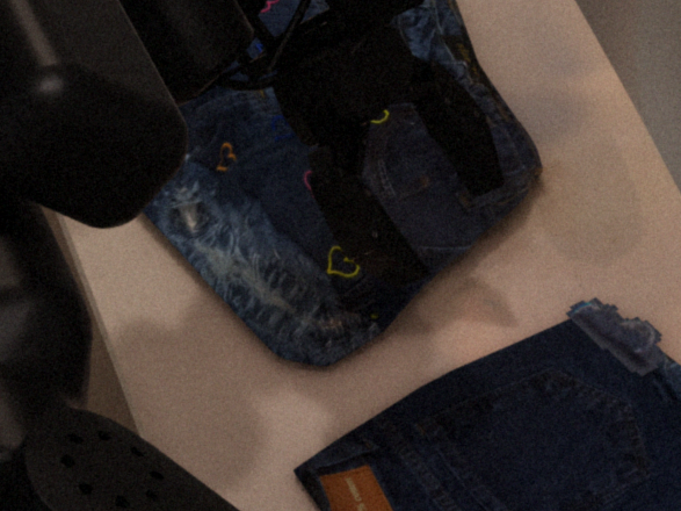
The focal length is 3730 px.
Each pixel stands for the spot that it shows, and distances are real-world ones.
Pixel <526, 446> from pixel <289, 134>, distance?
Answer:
approx. 32 centimetres
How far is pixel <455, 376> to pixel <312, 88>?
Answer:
approx. 23 centimetres
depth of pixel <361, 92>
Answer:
approx. 241 centimetres
